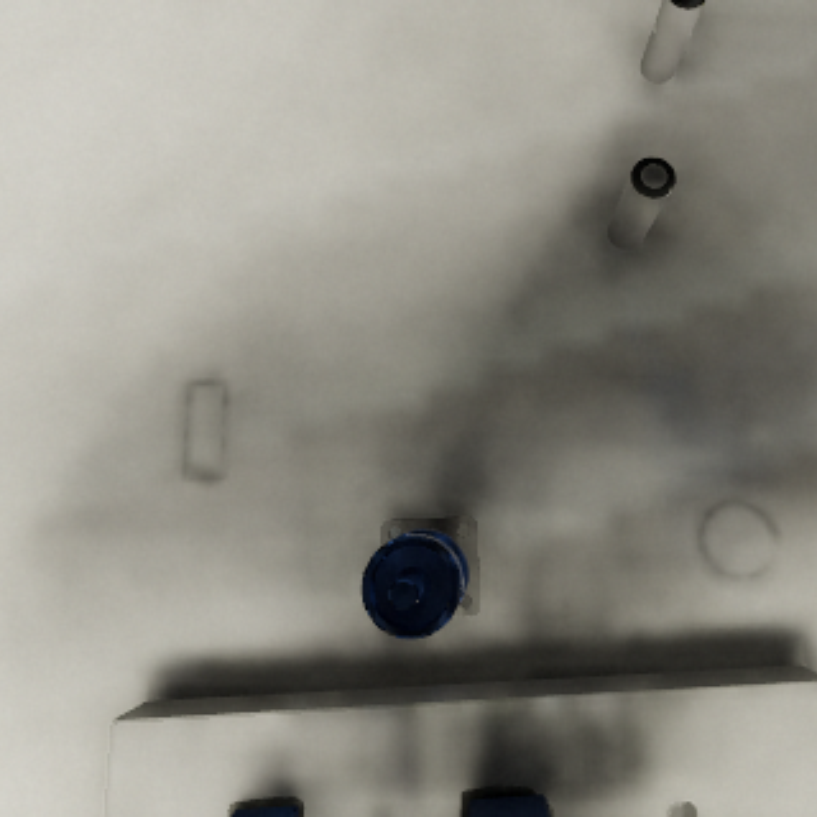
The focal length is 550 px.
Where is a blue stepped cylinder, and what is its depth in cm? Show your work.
Position in the image: (407, 598)
Edge pixels: (416, 529), (416, 637)
Span in the image = 637 − 529 = 108 px
Real span ≈ 1.4 cm
Distance from the camera = focal length × real span / span in the image = 550 × 1.4 / 108 = 7.1 cm
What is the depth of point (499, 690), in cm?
9.3
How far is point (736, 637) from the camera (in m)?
0.099
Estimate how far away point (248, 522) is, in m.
0.102
